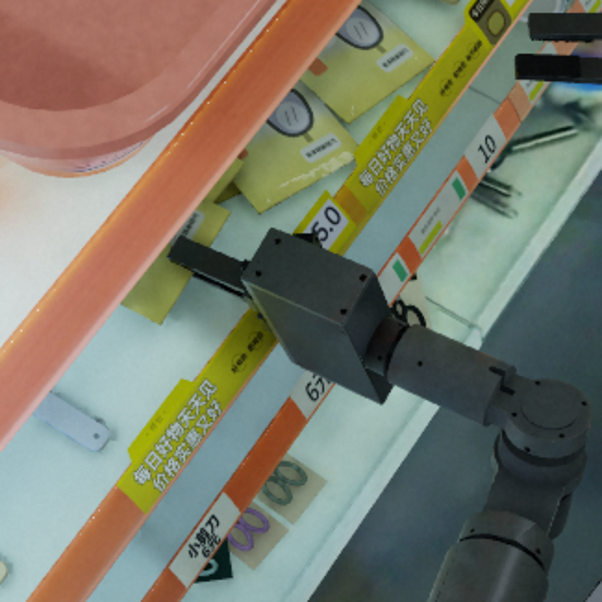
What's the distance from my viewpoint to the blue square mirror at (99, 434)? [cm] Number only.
110.1
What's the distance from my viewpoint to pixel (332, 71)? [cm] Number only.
126.1
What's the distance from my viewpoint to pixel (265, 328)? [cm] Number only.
113.9
